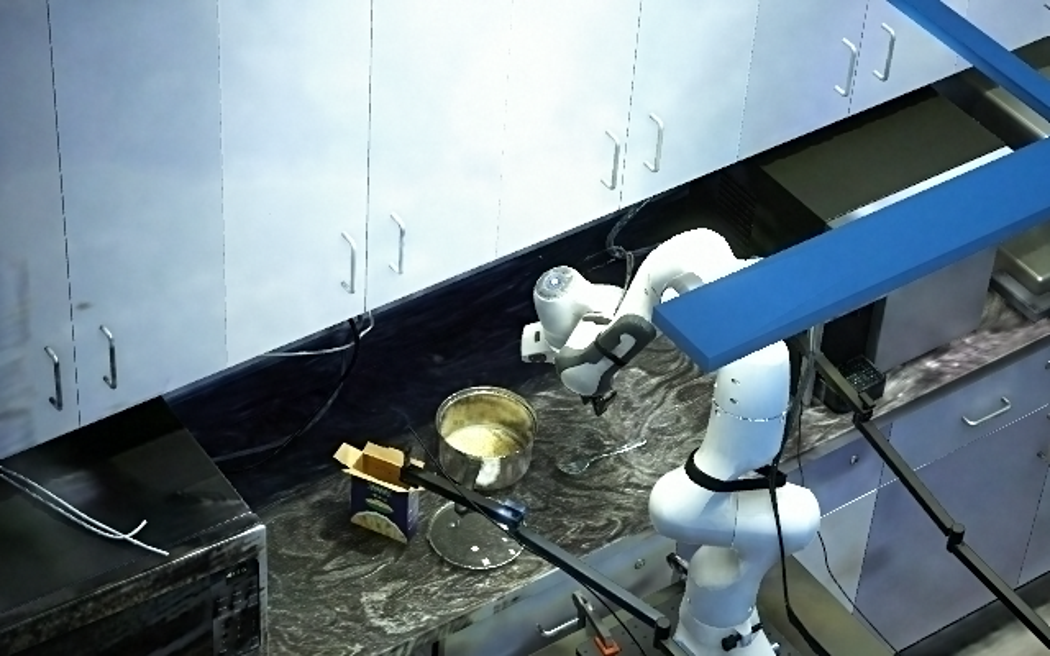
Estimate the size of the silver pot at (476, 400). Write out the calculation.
True size: about 17.5 cm
Edge pixels: (439, 442), (536, 434)
Size in the image = sqrt((536 - 439)^2 + (442 - 434)^2) = 97 px
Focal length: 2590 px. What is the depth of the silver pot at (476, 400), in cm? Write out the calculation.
Depth = focal length * true size / size in the image = 2590 * 17.5 / 97 = 467.3 cm
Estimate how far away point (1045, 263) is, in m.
4.871
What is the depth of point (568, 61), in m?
4.008
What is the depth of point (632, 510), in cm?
441.8
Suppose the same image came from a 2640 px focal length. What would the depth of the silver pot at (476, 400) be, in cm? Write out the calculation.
Depth = focal length * true size / size in the image = 2640 * 17.5 / 97 = 476.3 cm
